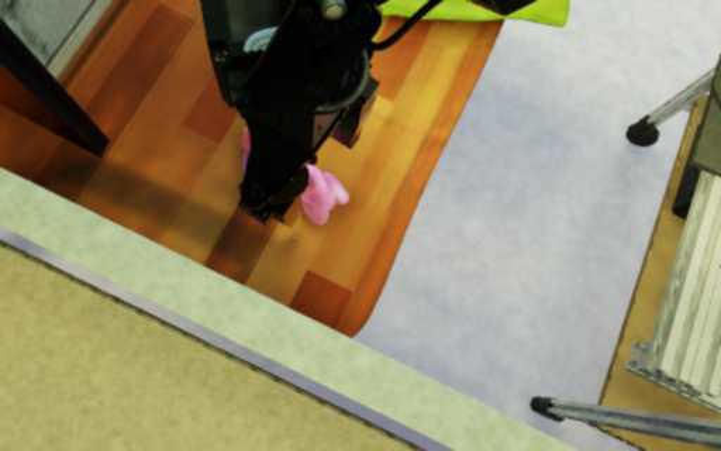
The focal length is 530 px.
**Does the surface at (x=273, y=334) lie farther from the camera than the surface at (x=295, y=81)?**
no

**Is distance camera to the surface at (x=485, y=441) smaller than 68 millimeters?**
no

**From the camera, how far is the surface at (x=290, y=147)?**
240 millimeters

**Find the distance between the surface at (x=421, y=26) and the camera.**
390 millimeters

